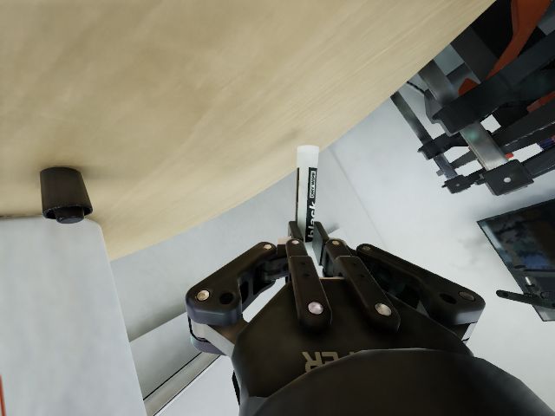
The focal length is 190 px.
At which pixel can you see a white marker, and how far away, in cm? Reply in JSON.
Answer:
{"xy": [303, 207], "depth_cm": 16.1}

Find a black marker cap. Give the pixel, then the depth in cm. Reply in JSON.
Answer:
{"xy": [62, 203], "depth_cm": 9.3}

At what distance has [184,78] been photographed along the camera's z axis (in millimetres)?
84

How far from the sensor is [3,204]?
107 mm

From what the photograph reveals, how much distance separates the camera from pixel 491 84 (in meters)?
0.213

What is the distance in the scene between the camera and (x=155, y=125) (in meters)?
0.100

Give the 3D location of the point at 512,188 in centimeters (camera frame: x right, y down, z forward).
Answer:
(26.2, -2.2, 21.4)

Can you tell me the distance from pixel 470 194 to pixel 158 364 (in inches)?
66.16

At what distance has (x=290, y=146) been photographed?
0.611 feet

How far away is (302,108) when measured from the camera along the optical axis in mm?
138

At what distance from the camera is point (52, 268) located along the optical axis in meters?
0.120

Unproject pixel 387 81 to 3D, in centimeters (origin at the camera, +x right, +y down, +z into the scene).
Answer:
(8.7, -10.0, 15.1)

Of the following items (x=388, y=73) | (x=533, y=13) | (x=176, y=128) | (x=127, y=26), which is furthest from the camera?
(x=533, y=13)

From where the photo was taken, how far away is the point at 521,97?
0.201 meters

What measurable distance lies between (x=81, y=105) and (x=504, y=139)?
0.348 metres

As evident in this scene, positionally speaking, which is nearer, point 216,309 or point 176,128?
point 216,309

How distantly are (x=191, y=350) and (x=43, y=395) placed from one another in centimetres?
32.5

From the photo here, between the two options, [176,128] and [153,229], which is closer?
[176,128]
